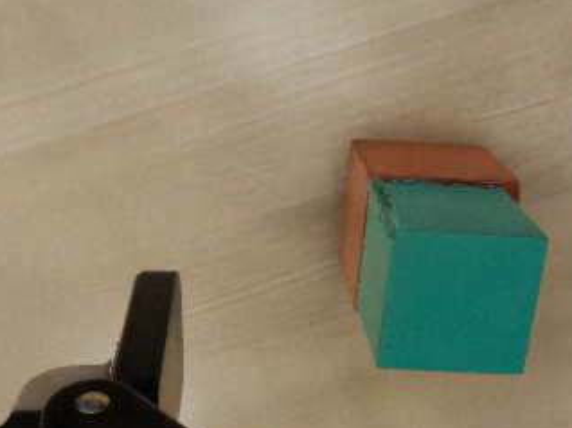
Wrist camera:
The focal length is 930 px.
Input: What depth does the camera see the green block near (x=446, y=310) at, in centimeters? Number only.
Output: 27.0
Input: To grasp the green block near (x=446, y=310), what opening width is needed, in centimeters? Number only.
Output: 5.8
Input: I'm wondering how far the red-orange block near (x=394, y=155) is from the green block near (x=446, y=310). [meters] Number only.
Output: 0.076
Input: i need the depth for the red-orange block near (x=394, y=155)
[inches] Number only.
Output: 12.9
